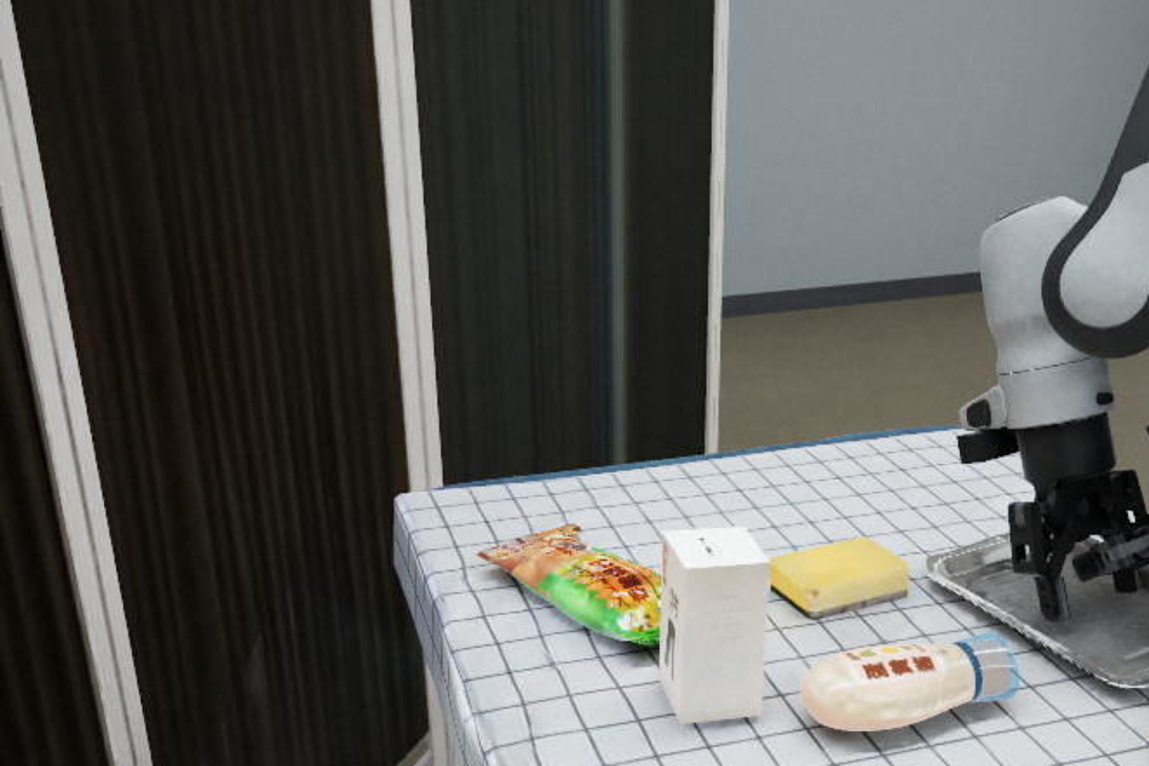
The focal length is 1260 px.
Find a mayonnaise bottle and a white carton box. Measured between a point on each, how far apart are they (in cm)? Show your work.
Mayonnaise bottle: pixel (936, 681), depth ≈ 90.8 cm
White carton box: pixel (702, 629), depth ≈ 89.6 cm
Offset across the image ≈ 17.4 cm
Depth offset = 90.8 - 89.6 = 1.2 cm
Total distance = √(offset across the image² + depth offset²) = √(17.4² + 1.2²) = 17.4 cm
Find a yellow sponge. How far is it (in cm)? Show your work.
Position in the image: (861, 579)
Edge pixels: (774, 593), (905, 562)
Size in the image = √((905 - 774)² + (593 - 562)²) = 135 px
True size ≈ 11.9 cm
Distance = focal length × true size / size in the image = 1260 × 11.9 / 135 = 111.1 cm
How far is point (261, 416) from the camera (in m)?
1.373
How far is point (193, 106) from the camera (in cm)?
120.7
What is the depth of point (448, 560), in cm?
117.6
